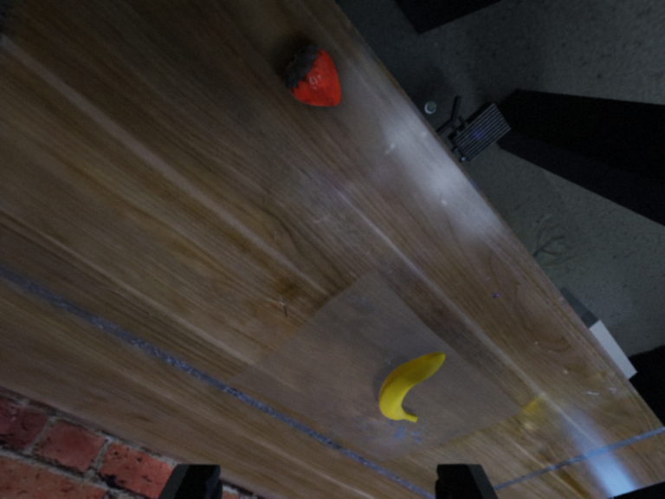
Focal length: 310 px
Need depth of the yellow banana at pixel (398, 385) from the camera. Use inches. About 17.6 inches.
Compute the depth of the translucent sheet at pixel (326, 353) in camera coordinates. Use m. About 0.455 metres.
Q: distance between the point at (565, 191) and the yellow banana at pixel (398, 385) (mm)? About 1230 millimetres.
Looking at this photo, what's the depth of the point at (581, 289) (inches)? About 58.3 inches.
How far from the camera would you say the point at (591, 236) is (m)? About 1.334 metres.
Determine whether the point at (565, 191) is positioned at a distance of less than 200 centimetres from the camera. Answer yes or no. Yes.
